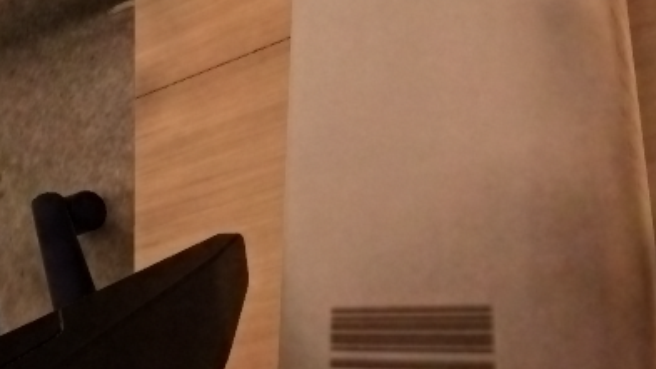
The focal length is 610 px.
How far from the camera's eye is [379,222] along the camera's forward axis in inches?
3.38

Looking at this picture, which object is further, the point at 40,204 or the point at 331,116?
the point at 40,204

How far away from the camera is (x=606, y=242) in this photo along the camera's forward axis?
0.074 metres

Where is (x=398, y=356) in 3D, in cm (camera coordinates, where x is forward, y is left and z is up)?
(8.1, -0.9, -2.2)

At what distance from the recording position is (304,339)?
0.091 metres

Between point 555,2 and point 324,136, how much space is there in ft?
0.128

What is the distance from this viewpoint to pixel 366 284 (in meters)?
0.085

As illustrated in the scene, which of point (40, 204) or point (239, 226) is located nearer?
point (239, 226)

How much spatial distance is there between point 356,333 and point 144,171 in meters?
0.131

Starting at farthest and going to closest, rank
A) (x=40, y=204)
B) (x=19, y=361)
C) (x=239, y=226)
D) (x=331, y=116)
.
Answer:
(x=40, y=204), (x=239, y=226), (x=331, y=116), (x=19, y=361)

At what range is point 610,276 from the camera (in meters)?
0.074

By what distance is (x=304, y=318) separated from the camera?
9.1 centimetres

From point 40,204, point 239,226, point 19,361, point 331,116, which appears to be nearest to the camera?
point 19,361

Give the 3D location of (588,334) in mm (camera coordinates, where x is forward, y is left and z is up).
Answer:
(72, -31, -18)

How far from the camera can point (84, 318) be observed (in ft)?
0.258

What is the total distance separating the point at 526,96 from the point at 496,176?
0.012m

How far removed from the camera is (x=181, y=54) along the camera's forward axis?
199mm

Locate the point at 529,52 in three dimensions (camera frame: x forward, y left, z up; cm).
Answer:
(7.9, -2.7, 1.8)

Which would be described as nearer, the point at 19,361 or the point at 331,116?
the point at 19,361

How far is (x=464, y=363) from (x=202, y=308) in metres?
0.040

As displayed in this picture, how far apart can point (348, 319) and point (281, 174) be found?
0.088 m

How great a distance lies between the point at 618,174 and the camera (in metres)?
0.078
